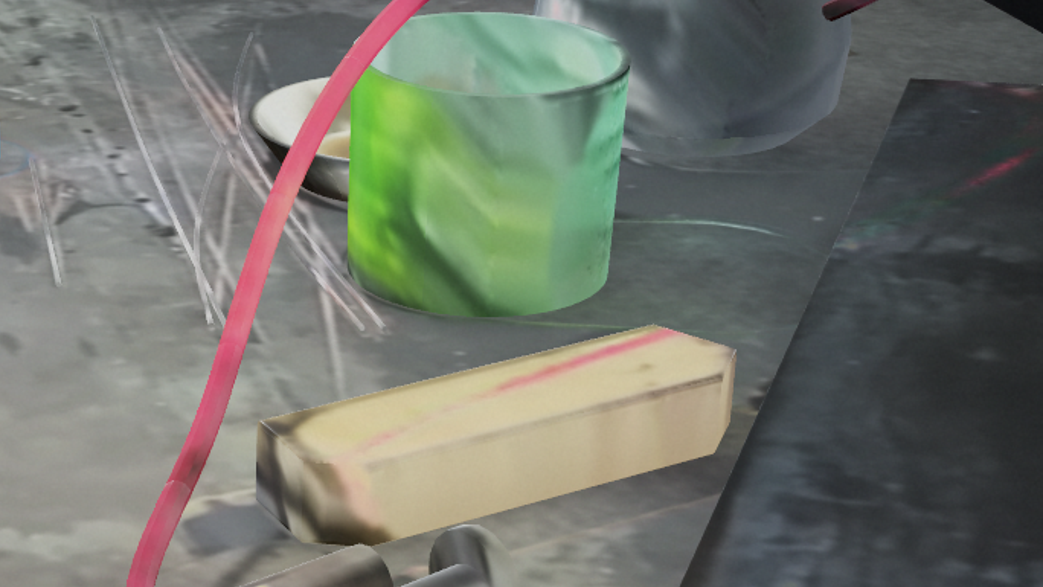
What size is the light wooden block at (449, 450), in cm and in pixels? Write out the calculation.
Real size ≈ 9.7 cm
Edges: (256, 498), (733, 381)
Size in the image = sqrt((733 - 256)^2 + (498 - 381)^2) = 491 px
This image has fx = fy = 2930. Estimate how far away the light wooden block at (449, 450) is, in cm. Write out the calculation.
Distance from the camera = focal length * real size / size in the image = 2930 * 9.7 / 491 = 57.9 cm
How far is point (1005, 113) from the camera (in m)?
0.698
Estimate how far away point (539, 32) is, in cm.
66.5
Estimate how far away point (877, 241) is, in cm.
61.9
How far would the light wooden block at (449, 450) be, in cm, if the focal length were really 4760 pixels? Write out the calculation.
Distance from the camera = focal length * real size / size in the image = 4760 * 9.7 / 491 = 94.0 cm
